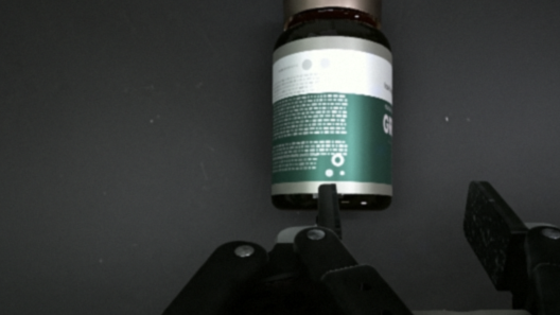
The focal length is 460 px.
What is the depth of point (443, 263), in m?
0.28
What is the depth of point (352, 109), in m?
0.22
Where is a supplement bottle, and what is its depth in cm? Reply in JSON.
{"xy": [346, 132], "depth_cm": 21.5}
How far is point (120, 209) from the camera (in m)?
0.27
